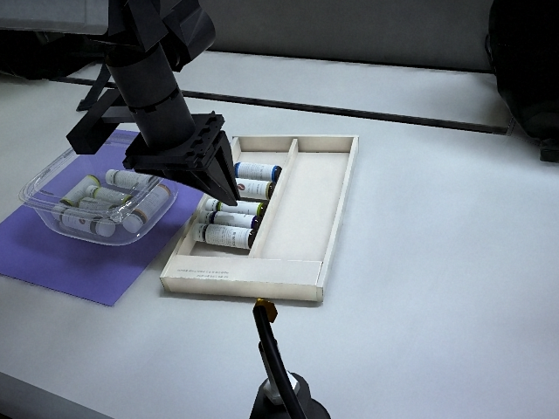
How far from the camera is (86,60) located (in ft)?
4.032

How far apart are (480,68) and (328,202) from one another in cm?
39.9

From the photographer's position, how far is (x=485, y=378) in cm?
54.4

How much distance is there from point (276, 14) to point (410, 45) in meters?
0.247

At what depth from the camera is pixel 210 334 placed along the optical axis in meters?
0.634

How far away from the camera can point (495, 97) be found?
90.8 centimetres

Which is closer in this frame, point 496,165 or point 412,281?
point 412,281

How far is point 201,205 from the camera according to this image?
0.766m

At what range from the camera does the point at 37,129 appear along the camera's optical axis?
1.050 meters

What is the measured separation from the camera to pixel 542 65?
762 millimetres

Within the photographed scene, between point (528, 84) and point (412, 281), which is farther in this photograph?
point (528, 84)

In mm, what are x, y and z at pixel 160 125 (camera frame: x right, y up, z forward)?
(-123, 87, 632)

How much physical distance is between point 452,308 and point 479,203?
6.76 inches

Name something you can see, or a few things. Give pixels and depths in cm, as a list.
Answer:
- cream box (313, 189): 79.6 cm
- white bottle (227, 233): 71.8 cm
- purple mat (84, 266): 74.6 cm

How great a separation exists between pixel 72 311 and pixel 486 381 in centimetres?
44.7

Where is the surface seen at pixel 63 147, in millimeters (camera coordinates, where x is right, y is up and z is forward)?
(-346, 99, 987)

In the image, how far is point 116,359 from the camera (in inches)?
24.75

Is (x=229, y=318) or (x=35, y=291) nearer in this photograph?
(x=229, y=318)
